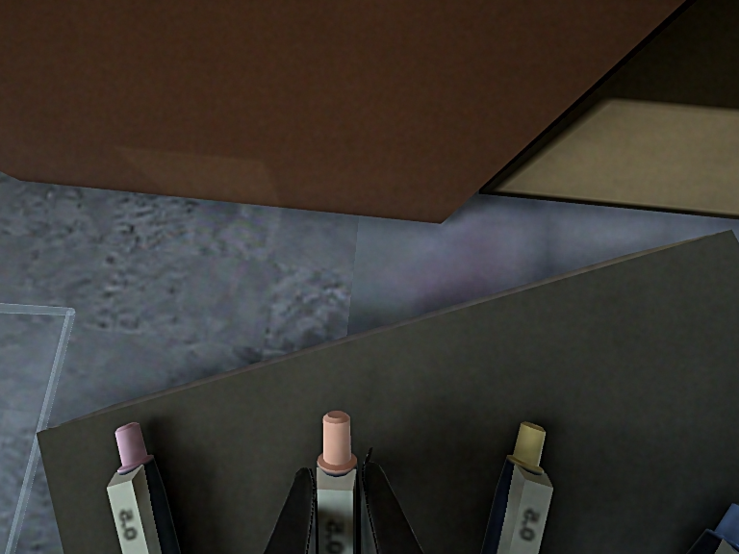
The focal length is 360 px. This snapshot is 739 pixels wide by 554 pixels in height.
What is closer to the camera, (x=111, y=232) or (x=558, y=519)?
(x=558, y=519)

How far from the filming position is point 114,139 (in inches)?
3.94

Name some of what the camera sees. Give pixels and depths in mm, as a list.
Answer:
- pink topped pen (136, 524): 86 mm
- peach topped pen (334, 514): 76 mm

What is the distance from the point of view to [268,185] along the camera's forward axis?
129 millimetres

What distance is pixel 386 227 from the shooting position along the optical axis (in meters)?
0.16

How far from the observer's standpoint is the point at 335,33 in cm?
6.0

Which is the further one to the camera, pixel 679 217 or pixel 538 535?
pixel 679 217

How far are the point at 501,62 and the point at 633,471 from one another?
0.12 meters

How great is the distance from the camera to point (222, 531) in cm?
9.9

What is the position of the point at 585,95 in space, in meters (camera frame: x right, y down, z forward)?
(0.053, -0.045, 0.099)

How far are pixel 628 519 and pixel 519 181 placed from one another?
112mm

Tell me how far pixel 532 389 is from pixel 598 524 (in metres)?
0.04

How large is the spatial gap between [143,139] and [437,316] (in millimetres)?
102

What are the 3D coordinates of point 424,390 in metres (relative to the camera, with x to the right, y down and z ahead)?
(0.015, 0.034, 0.111)

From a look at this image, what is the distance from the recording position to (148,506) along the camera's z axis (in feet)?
0.29

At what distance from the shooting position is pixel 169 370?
0.14m

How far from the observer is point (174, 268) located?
14.5 cm

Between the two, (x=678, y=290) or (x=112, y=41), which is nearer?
(x=112, y=41)
